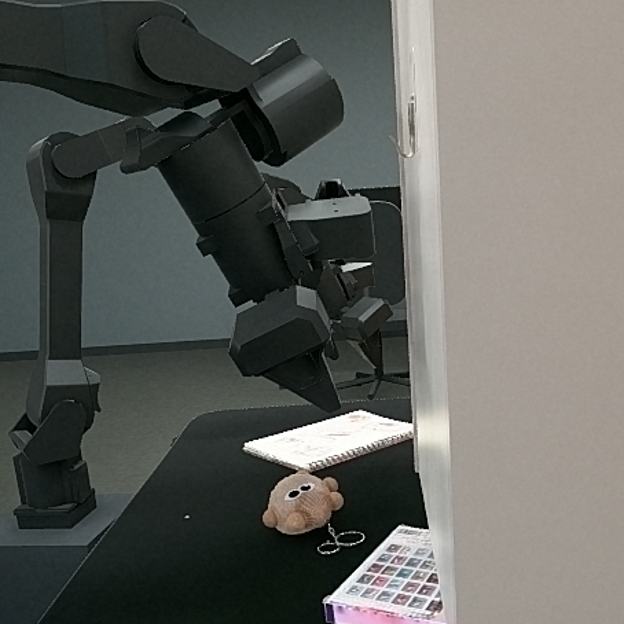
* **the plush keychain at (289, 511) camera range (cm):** 70.0
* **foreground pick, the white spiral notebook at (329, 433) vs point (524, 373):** point (524, 373)
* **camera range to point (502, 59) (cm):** 28.0
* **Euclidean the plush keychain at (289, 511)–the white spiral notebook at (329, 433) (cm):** 33.3
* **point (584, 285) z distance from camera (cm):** 28.8
